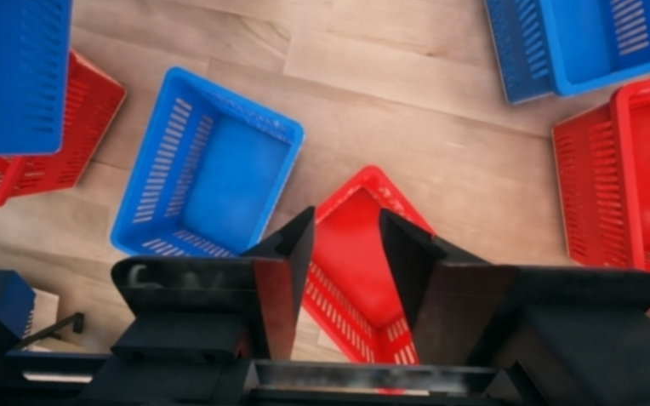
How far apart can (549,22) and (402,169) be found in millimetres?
130

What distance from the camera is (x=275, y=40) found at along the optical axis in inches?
8.24

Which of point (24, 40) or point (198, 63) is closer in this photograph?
point (24, 40)

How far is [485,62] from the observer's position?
0.646 ft

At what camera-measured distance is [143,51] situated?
0.723 ft

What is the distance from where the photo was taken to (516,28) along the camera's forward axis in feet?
0.54

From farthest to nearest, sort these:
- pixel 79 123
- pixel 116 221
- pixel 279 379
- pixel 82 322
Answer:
1. pixel 82 322
2. pixel 79 123
3. pixel 116 221
4. pixel 279 379

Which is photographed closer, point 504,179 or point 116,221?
point 116,221

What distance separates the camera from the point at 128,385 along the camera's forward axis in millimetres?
38

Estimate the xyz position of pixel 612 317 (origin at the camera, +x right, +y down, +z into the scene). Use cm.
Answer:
(5.3, 2.1, 3.9)

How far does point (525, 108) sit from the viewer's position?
7.80 inches

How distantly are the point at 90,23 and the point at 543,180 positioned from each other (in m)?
0.49

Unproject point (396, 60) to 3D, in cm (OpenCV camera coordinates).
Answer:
(6.8, -13.7, 20.3)

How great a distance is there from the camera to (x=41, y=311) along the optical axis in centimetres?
24.4

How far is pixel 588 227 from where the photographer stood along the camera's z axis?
178mm

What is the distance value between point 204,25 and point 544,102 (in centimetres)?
33.8

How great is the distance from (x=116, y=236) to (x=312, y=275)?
0.17 meters
